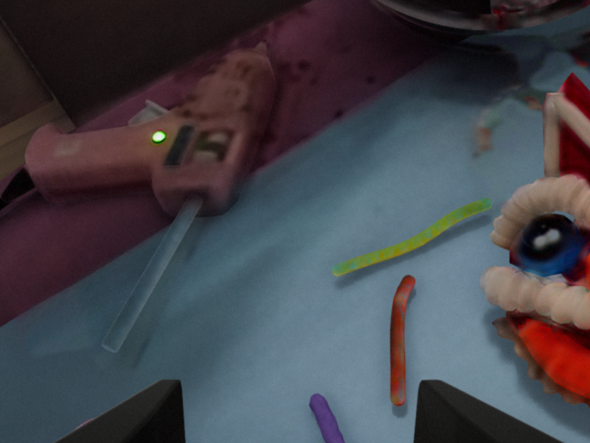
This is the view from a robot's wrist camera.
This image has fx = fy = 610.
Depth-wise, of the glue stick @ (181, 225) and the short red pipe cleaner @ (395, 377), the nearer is the short red pipe cleaner.
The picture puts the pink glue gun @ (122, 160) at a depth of 29 cm.
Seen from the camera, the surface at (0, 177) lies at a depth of 149 cm.
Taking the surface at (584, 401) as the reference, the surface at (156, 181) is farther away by 9 cm.
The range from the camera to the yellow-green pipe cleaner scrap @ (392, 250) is 24 cm.
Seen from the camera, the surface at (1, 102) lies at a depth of 31 cm.
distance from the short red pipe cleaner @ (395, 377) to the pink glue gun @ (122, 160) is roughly 16 cm
